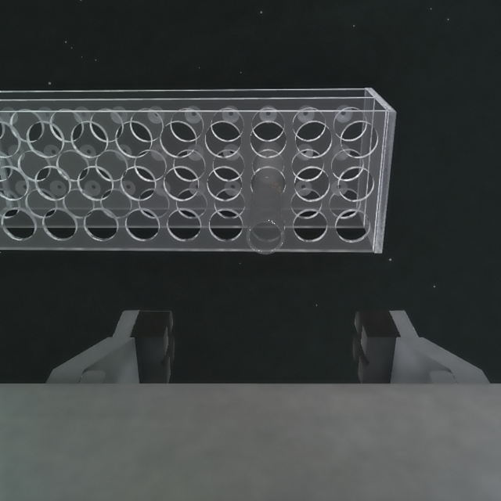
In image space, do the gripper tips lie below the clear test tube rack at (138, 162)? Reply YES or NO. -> YES
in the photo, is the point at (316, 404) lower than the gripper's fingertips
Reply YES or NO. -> YES
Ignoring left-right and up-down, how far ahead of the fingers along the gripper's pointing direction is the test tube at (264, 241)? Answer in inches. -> 2.7 inches
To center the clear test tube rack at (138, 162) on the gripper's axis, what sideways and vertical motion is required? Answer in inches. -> left 2.6 inches, then up 0.6 inches
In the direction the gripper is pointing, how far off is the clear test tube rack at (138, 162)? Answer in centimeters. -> 14.2 centimeters
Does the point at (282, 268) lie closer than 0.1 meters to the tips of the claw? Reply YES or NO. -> NO
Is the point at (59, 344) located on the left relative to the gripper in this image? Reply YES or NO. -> YES
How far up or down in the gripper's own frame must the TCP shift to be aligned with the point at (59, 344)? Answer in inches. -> down 6.2 inches
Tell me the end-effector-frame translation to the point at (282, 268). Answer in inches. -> right 0.8 inches, then down 3.3 inches, then forward 8.4 inches
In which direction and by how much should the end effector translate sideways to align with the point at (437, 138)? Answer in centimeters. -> right 11.9 centimeters
